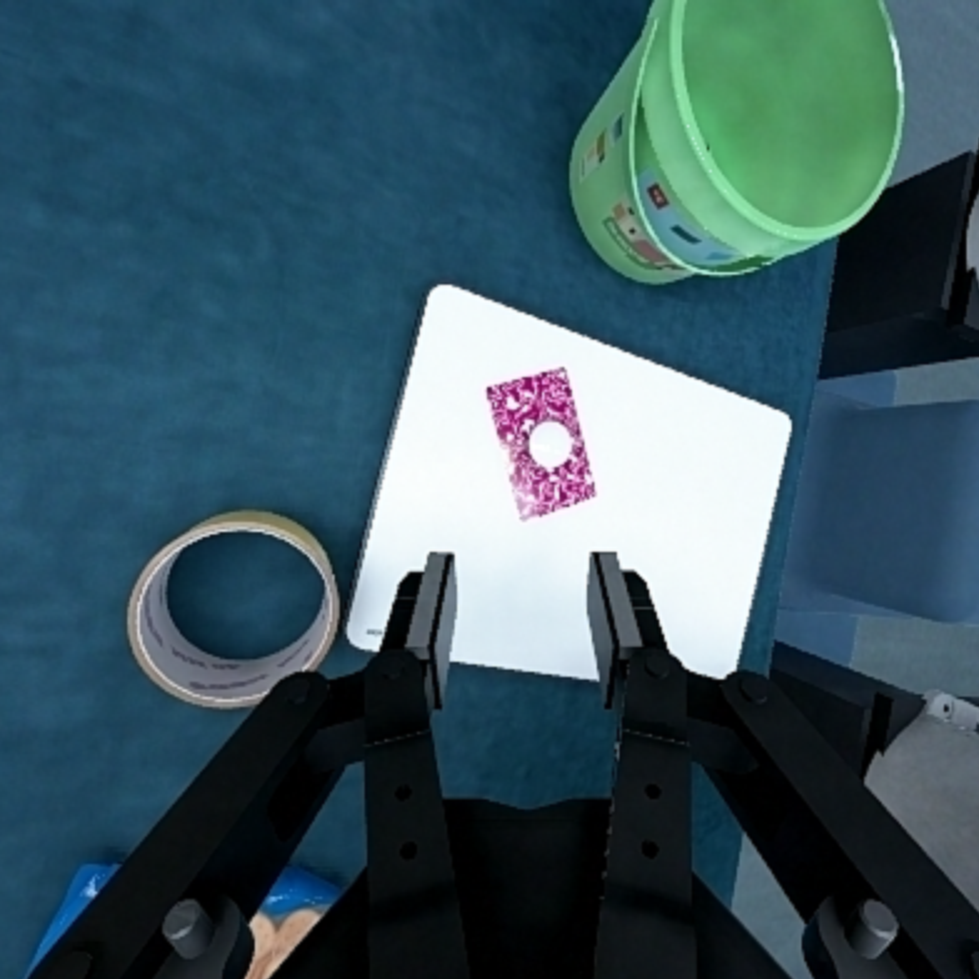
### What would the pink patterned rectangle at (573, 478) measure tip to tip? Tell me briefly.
8.5 cm.

